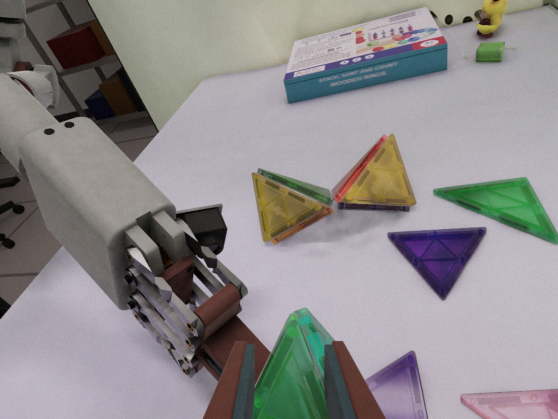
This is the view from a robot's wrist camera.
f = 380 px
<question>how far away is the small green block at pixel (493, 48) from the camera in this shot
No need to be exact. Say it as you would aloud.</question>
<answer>forty-eight centimetres</answer>
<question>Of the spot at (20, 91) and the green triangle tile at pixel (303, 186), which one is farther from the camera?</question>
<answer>the green triangle tile at pixel (303, 186)</answer>
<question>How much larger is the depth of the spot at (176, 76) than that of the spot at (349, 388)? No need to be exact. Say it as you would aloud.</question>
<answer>sixty-seven centimetres</answer>
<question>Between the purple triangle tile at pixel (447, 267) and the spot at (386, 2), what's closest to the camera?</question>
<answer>the purple triangle tile at pixel (447, 267)</answer>
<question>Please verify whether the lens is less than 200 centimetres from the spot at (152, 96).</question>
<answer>yes</answer>
